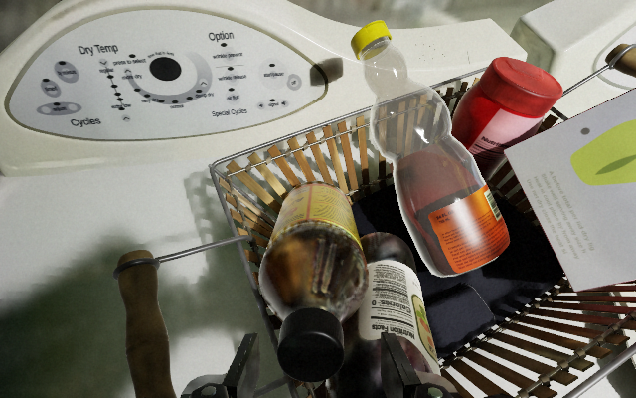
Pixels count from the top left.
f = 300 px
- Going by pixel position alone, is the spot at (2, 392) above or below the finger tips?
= below
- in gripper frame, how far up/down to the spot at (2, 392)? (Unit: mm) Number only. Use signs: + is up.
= -96
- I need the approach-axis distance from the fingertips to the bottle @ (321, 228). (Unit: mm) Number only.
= 42
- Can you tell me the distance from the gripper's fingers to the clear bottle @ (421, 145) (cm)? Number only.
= 18.3
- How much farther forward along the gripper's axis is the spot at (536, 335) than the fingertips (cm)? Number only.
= 8.4
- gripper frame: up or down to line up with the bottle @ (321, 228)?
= up
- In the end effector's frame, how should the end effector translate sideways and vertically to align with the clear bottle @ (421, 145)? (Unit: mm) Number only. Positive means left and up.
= -87, 108
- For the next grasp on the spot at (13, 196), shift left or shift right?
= left
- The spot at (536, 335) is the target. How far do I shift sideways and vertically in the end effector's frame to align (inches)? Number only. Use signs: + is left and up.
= -6.6, -1.6
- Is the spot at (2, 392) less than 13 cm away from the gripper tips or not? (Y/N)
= N
